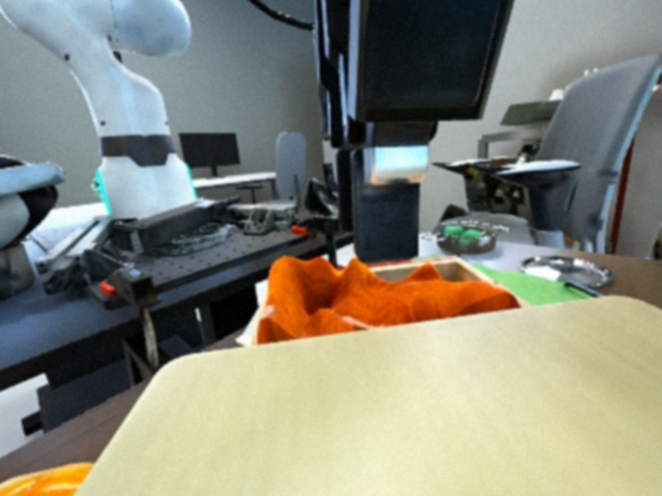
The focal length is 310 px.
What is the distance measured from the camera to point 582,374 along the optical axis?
0.219ft

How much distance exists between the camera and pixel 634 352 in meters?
0.071

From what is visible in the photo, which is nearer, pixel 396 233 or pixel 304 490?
pixel 304 490

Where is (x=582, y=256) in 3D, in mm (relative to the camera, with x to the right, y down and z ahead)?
(358, 13, 408)

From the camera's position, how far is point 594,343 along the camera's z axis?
7.6 centimetres

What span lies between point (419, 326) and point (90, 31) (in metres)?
0.646

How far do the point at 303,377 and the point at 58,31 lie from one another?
0.646 m

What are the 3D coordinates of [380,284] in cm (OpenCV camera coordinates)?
(2.4, 1.7, 14.3)

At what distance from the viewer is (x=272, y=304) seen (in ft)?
0.384

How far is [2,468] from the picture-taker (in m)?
0.195

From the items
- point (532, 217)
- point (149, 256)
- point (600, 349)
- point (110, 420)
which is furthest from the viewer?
point (532, 217)

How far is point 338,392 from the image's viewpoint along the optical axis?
2.77 inches

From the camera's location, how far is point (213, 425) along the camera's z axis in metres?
0.066

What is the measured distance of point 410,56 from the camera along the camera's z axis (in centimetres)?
5.9

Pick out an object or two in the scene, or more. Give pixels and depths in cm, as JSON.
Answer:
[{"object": "grey office chair", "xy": [596, 146], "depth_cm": 91.3}, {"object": "silver pot", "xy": [470, 245], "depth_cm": 44.1}]

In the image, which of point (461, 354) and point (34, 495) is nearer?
point (461, 354)

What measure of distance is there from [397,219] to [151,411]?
0.080 meters

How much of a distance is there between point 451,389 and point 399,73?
0.069 metres
